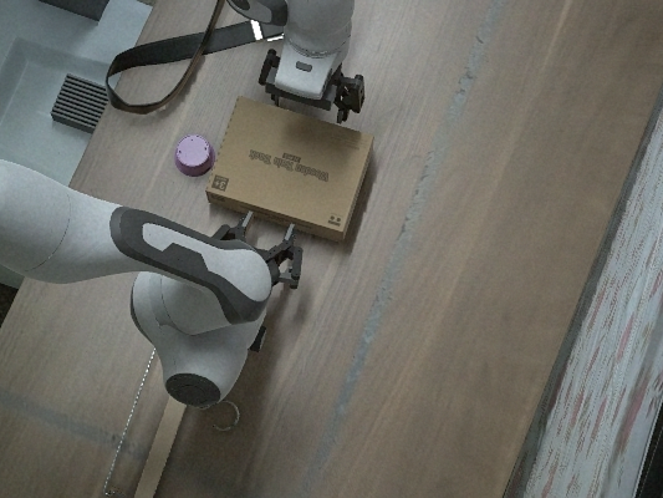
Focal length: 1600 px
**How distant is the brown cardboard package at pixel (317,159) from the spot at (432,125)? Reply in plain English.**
The spot at (432,125) and the brown cardboard package at pixel (317,159) are 0.6 feet apart.

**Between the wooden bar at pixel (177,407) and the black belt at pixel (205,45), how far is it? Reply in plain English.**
The distance from the black belt at pixel (205,45) to the wooden bar at pixel (177,407) is 1.7 feet.

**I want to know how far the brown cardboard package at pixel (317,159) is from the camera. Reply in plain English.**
Judging by eye, the brown cardboard package at pixel (317,159) is 7.3 feet from the camera.

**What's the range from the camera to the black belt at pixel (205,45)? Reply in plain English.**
The black belt at pixel (205,45) appears at a camera distance of 7.6 feet.

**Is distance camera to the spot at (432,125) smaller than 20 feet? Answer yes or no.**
yes

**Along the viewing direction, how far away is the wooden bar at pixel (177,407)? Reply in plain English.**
In camera coordinates, the wooden bar at pixel (177,407) has a depth of 7.1 feet.

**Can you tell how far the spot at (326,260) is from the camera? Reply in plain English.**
Relative to the camera, the spot at (326,260) sits at a depth of 7.4 feet.

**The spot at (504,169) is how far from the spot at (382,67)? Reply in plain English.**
A straight line from the spot at (382,67) to the spot at (504,169) would be 0.8 feet long.

